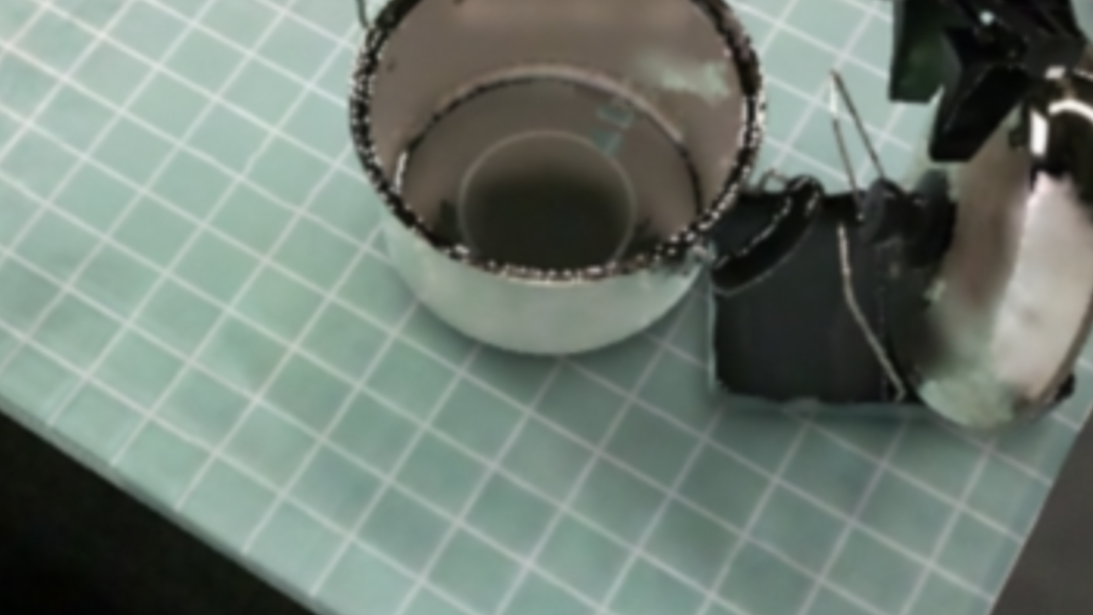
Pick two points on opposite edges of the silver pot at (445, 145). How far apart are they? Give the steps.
True size ≈ 22.6 cm
Opposite edges: (373, 187), (730, 8)
Apparent size = √((730 - 373)² + (187 - 8)²) = 399 px
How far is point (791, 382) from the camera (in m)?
0.877
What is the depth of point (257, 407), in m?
0.888
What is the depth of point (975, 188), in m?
0.741
